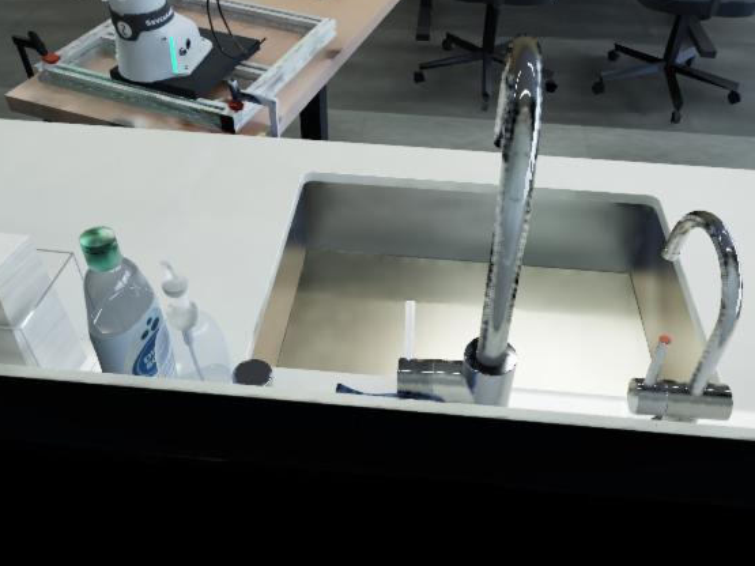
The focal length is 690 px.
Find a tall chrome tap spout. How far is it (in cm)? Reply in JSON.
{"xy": [508, 231], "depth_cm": 55.7}
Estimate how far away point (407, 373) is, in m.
0.700
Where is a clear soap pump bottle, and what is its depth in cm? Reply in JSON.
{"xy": [193, 342], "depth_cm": 67.1}
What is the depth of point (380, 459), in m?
0.701
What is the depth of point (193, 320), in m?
0.663
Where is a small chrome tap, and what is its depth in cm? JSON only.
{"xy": [698, 393], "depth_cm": 68.4}
